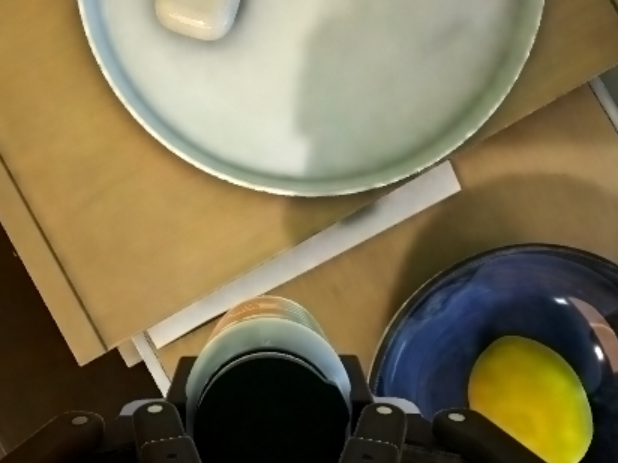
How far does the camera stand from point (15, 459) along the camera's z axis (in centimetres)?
12.3

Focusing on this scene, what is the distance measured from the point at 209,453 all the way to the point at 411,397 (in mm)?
238

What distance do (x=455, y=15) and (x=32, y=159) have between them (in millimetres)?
260

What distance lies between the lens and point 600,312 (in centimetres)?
35.6

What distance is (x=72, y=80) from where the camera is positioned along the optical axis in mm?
322

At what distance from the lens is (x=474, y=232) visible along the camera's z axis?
379 mm

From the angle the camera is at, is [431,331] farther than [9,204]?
Yes

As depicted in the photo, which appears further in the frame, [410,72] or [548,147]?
[548,147]

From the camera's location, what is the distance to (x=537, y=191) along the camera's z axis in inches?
15.09

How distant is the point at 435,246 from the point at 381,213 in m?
0.042

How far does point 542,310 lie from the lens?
36.5 cm

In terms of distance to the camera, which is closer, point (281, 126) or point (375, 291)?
point (281, 126)

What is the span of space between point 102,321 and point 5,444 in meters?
0.118

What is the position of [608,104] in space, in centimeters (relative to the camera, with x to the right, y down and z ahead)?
(19.6, -8.4, 38.9)

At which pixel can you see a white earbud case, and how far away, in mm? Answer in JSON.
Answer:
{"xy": [195, 6], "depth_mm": 300}

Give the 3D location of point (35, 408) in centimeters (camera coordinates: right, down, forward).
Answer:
(-20.2, 13.1, 40.6)

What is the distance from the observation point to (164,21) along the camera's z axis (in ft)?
1.002

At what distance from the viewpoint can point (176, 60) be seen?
0.320 meters
